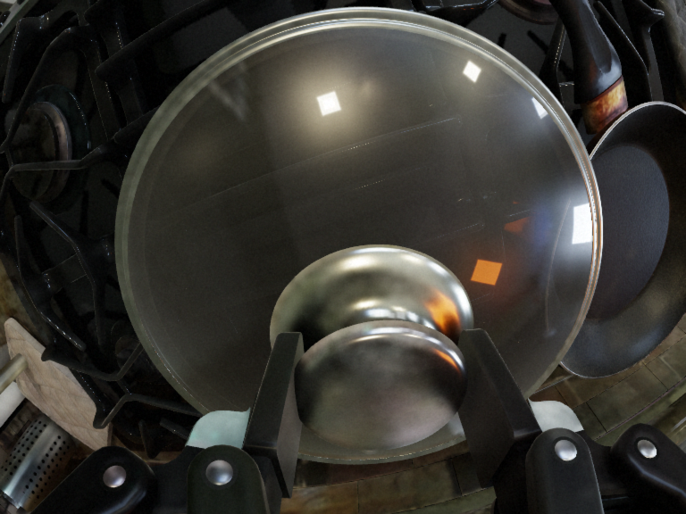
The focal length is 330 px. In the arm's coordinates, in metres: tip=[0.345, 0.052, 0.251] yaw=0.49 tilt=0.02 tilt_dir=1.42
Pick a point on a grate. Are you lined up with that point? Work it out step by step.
Grate: at (643, 89)
Going straight down, the gripper lands at: (352, 214)
Error right in the picture ≈ 0.218 m
Error up in the picture ≈ 0.120 m
Picture right, in the arm's axes = (cos(yaw), sin(yaw)) = (cos(0.49), sin(0.49)) = (0.882, 0.471)
Picture up, in the arm's axes = (-sin(yaw), cos(yaw)) = (-0.471, 0.882)
Move = error right × picture right + error up × picture up = 0.218 × (0.882, 0.471) + 0.120 × (-0.471, 0.882) = (0.136, 0.209) m
Goal = tip + move = (0.345, 0.052) + (0.136, 0.209) = (0.481, 0.261) m
Distance to move = √(0.136² + 0.209²) = 0.249 m
Lined up (within 0.02 m)? 0.249 ≥ 0.02, so no
